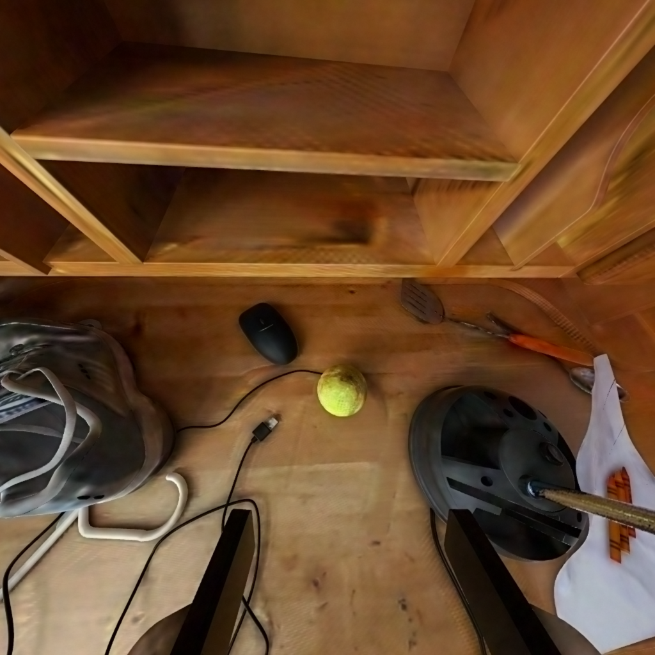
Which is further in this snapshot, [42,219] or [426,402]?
[426,402]

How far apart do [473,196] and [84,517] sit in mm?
466

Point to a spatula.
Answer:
(539, 345)

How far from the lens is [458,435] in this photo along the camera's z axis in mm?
258

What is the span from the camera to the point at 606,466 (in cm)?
27.1

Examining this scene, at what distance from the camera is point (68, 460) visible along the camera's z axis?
15.3cm

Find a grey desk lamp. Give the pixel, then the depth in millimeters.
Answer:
(538, 515), 232 millimeters

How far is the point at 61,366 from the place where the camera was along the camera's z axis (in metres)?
0.210

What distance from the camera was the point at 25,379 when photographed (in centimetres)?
17.5

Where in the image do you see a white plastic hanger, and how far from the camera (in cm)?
(142,535), 20.9 cm

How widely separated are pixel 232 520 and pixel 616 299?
55.3 cm

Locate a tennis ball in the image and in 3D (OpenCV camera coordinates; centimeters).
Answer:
[343, 384], at (1.9, 6.5, 23.3)

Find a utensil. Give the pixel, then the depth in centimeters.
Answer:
(577, 374), 32.4 centimeters

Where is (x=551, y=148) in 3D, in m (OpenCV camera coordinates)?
(0.120, -0.095, 0.109)

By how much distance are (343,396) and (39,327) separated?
36.6 centimetres

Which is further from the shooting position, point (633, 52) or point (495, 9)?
point (495, 9)

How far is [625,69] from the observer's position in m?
0.085

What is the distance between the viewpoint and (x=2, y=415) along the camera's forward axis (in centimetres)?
16.1

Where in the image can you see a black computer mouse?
(256, 321)

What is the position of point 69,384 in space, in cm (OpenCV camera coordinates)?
(-24.2, 5.4, 19.2)

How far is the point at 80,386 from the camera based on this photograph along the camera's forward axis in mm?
198

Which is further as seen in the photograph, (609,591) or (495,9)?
(609,591)

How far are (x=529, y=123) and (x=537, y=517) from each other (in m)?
0.369
